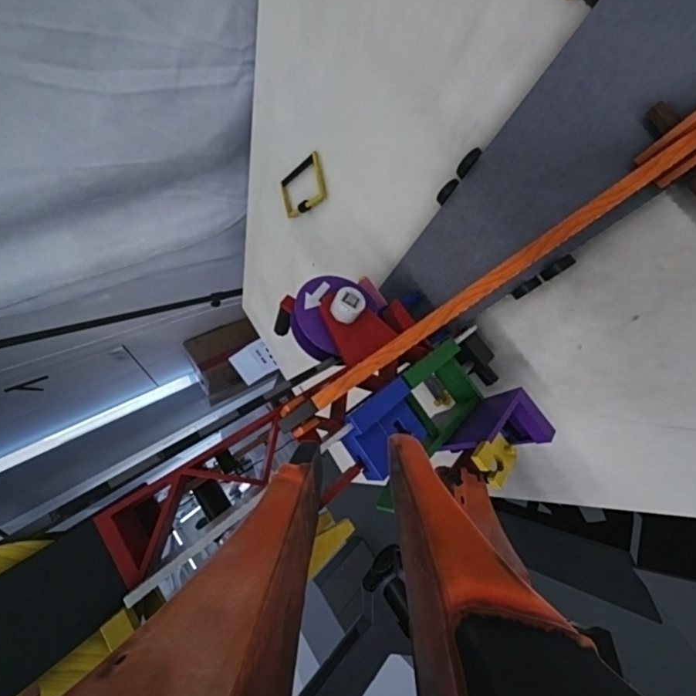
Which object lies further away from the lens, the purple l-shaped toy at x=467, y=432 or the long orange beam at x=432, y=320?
The purple l-shaped toy
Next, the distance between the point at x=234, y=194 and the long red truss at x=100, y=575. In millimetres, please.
690 millimeters
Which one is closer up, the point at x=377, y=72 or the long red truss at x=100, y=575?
The long red truss at x=100, y=575
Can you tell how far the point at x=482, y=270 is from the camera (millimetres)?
220 millimeters
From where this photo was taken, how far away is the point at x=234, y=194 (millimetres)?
603 millimeters
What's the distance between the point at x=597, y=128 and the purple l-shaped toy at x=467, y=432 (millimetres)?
201 millimeters
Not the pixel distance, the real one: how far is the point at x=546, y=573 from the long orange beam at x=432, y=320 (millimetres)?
487 millimeters
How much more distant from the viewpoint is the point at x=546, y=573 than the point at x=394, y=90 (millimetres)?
106 millimeters
